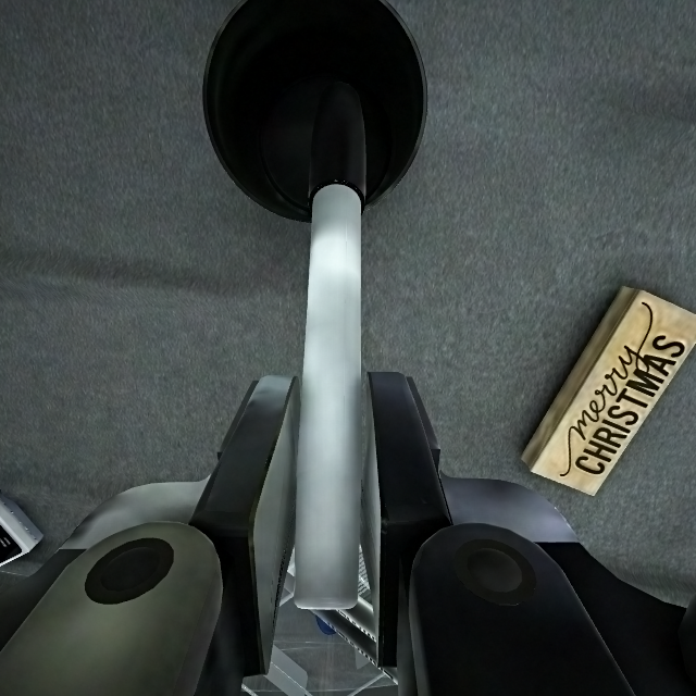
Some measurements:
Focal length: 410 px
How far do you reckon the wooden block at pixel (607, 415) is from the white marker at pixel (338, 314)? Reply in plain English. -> Somewhere around 26.5cm.
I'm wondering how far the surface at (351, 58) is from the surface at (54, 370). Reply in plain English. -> 27.4cm or so.
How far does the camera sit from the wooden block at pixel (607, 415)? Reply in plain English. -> Estimated at 27.2cm.
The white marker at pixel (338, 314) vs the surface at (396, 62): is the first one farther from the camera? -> no
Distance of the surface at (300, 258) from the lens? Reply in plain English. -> Roughly 27.0cm from the viewpoint.
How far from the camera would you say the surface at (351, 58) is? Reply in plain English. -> It's 19.5cm away.
